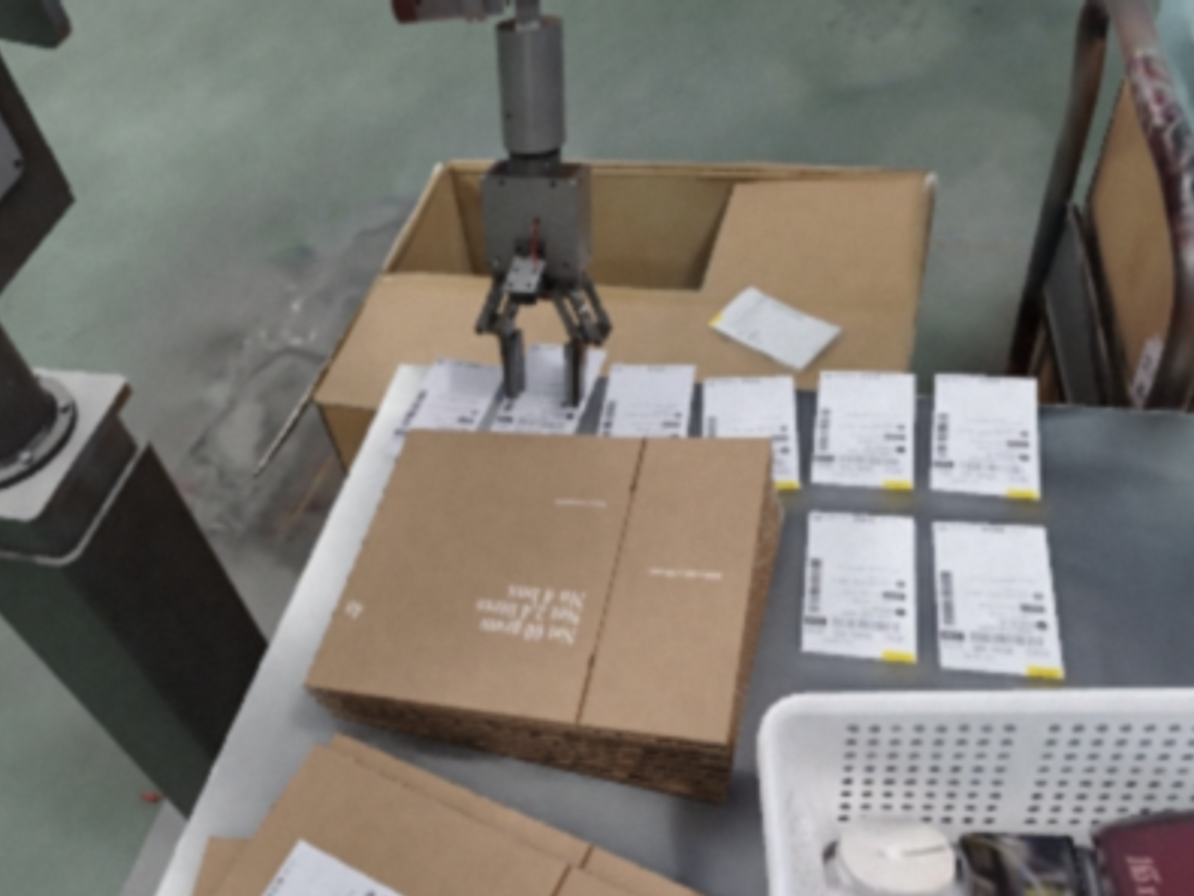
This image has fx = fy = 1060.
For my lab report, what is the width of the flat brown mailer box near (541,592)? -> 29.8 centimeters
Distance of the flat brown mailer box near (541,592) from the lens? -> 76.7 centimeters
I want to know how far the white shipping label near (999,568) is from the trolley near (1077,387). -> 49.5 centimeters
